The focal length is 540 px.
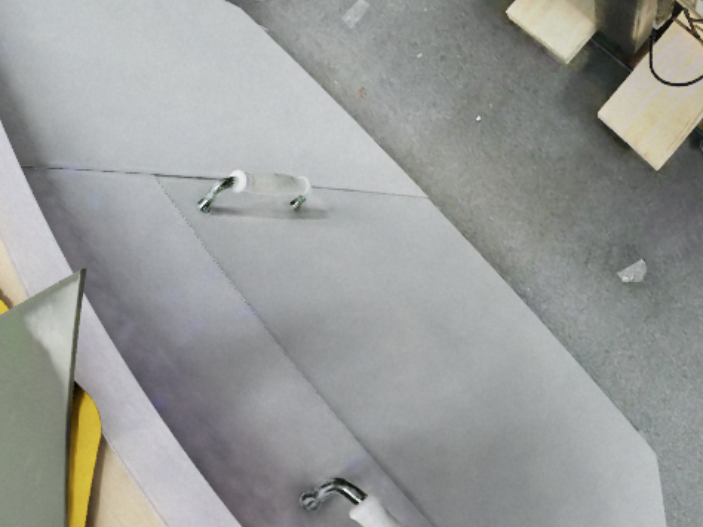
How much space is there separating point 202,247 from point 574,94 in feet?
2.61

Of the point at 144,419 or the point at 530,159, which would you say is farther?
the point at 530,159

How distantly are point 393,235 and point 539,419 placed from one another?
0.897 feet

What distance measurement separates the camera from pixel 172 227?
338mm

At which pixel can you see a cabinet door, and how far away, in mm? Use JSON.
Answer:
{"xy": [401, 267], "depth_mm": 578}

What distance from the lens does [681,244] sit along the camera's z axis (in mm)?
821

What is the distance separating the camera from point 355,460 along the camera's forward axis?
0.961 ft

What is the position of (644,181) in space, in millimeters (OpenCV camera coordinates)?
(518, -142, 843)

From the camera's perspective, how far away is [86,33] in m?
0.45

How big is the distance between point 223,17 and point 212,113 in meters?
0.48

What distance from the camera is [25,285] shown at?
19.4 centimetres

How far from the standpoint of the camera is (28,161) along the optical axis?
27.8cm

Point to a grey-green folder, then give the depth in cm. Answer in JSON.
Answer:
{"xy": [9, 466], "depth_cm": 19.3}

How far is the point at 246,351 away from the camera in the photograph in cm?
30.2

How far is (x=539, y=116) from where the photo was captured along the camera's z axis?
91.9 centimetres

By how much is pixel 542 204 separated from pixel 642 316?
28.0 cm

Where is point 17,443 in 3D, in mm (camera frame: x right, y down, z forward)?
(-140, 76, 186)

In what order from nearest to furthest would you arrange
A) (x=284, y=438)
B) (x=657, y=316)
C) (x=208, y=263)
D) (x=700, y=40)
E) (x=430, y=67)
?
(x=284, y=438)
(x=208, y=263)
(x=700, y=40)
(x=657, y=316)
(x=430, y=67)

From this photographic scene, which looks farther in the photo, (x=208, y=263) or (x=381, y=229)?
(x=381, y=229)
